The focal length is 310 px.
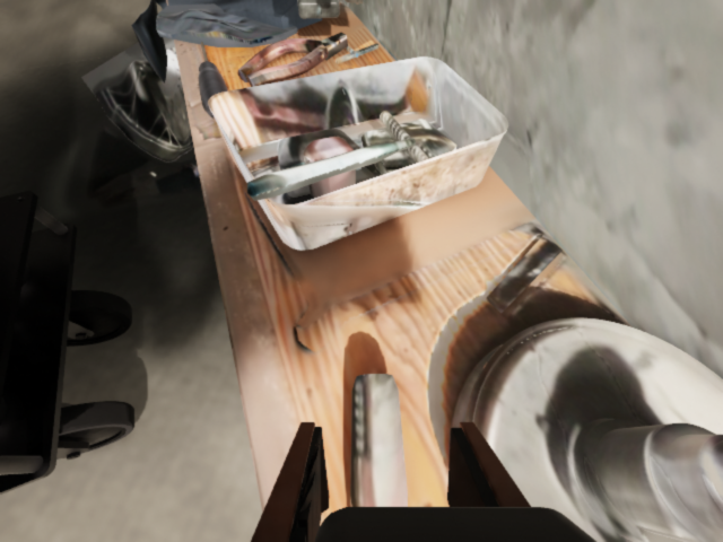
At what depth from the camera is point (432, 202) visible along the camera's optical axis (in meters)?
0.253

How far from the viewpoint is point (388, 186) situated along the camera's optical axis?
211 mm

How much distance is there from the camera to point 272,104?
266 millimetres

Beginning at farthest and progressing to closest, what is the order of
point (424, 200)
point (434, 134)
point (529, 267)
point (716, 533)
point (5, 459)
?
1. point (5, 459)
2. point (434, 134)
3. point (424, 200)
4. point (529, 267)
5. point (716, 533)

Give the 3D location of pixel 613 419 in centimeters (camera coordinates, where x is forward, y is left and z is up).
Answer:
(14.6, -12.0, -7.0)

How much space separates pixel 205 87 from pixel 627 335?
0.385 metres

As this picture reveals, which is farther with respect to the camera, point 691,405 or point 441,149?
point 441,149

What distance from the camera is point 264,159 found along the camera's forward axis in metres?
0.280

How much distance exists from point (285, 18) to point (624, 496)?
53.4cm

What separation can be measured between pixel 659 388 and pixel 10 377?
2.537ft

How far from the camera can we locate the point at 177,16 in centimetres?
40.8

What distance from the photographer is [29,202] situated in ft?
1.780

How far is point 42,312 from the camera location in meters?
0.534

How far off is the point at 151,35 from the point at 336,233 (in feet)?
2.159

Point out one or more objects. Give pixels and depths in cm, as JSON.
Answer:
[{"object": "red handled pliers", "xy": [254, 78], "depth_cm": 33.0}, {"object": "ridged thin rod", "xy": [399, 130], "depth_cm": 25.3}]

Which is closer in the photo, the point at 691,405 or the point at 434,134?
the point at 691,405

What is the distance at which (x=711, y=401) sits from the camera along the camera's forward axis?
6.09 inches

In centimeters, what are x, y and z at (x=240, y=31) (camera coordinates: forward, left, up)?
(39.8, 15.6, 30.9)
